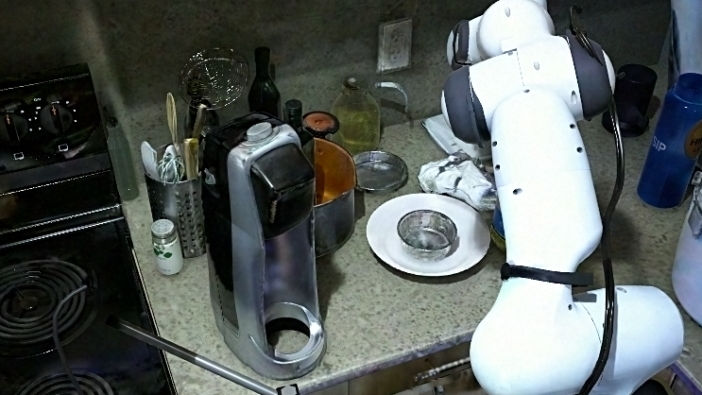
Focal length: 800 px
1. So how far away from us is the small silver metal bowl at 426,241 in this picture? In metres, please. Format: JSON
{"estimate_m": 1.52}
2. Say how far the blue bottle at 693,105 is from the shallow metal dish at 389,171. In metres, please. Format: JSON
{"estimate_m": 0.60}
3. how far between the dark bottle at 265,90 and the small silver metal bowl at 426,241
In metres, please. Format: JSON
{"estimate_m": 0.43}
